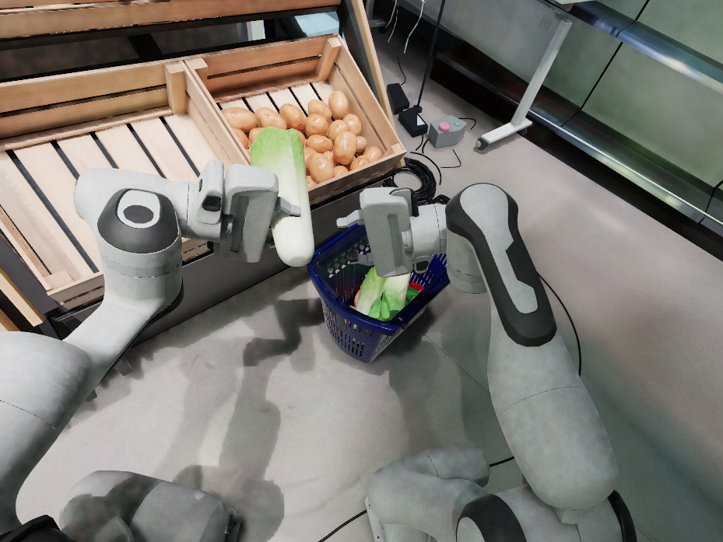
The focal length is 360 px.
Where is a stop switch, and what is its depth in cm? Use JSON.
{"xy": [450, 127], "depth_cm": 192.7}
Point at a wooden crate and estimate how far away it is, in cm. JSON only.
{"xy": [104, 120], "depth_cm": 81.4}
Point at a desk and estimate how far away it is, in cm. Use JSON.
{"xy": [496, 19], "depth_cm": 188.2}
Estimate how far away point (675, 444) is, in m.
1.28
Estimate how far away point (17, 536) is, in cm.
29.6
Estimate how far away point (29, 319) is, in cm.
66.8
